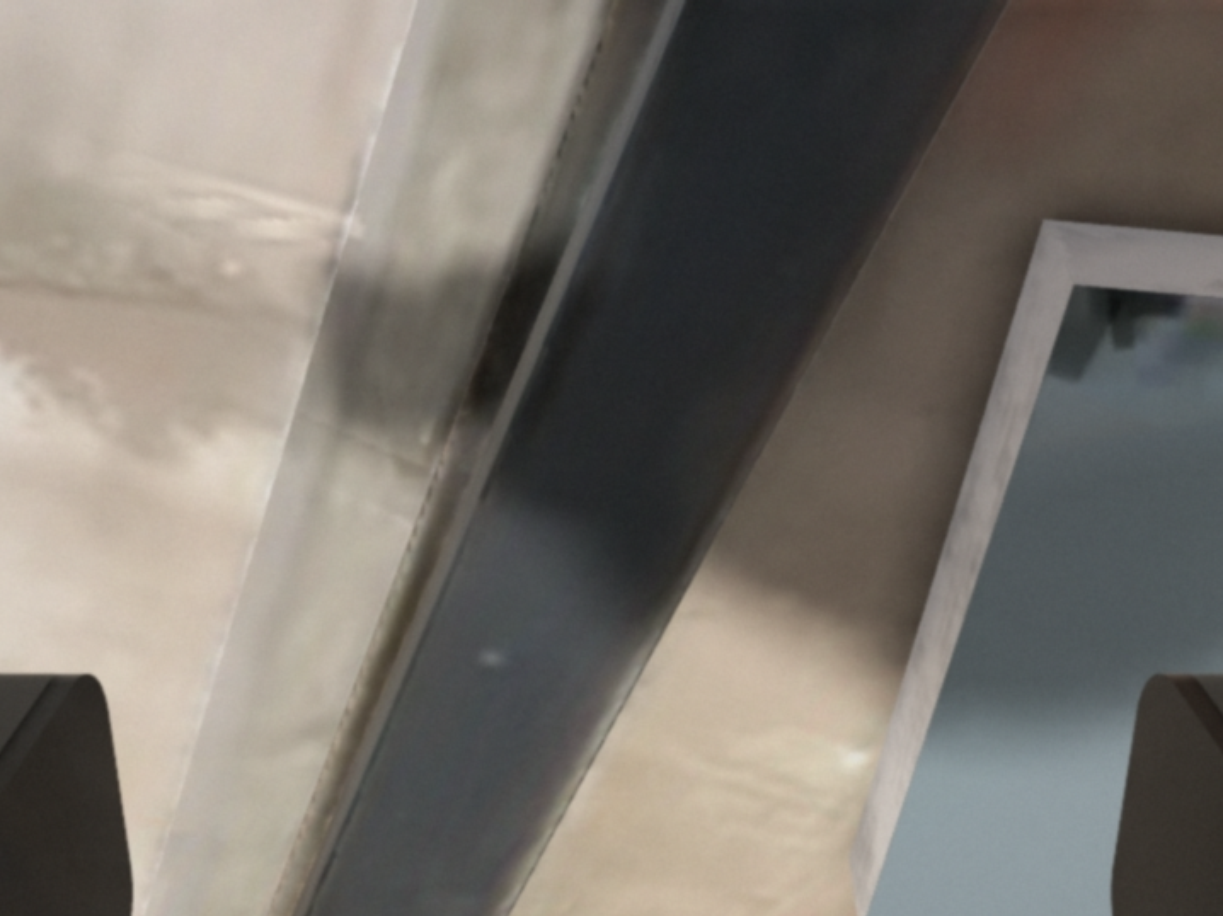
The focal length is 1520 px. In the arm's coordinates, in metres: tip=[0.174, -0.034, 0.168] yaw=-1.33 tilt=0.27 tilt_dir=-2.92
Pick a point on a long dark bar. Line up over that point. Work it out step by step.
Long dark bar: at (631, 370)
Where the gripper would land: (620, 40)
Gap right in the image: about 0.001 m
Gap up in the image: about -0.032 m
Image right, in the arm's axes = (cos(yaw), sin(yaw)) = (cos(-1.33), sin(-1.33)) = (0.238, -0.971)
Image up, in the arm's axes = (-sin(yaw), cos(yaw)) = (0.971, 0.238)
Move = gap right * image right + gap up * image up = 0.001 * (0.238, -0.971) + (-0.032) * (0.971, 0.238) = (-0.031, -0.009) m
Target = tip + move = (0.174, -0.034) + (-0.031, -0.009) = (0.143, -0.043) m
Distance to move = sqrt((-0.031)^2 + (-0.009)^2) = 0.032 m
Lined up already (within 0.02 m)? 0.032 >= 0.02, so no
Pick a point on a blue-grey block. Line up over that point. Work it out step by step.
Blue-grey block: at (1111, 443)
Where the gripper would land: (620, 40)
Gap right in the image: about 0.072 m
Gap up in the image: about -0.053 m
Image right, in the arm's axes = (cos(yaw), sin(yaw)) = (cos(-1.33), sin(-1.33)) = (0.238, -0.971)
Image up, in the arm's axes = (-sin(yaw), cos(yaw)) = (0.971, 0.238)
Move = gap right * image right + gap up * image up = 0.072 * (0.238, -0.971) + (-0.053) * (0.971, 0.238) = (-0.034, -0.083) m
Target = tip + move = (0.174, -0.034) + (-0.034, -0.083) = (0.140, -0.117) m
Distance to move = sqrt((-0.034)^2 + (-0.083)^2) = 0.090 m
Lined up already (within 0.02 m)? 0.090 >= 0.02, so no
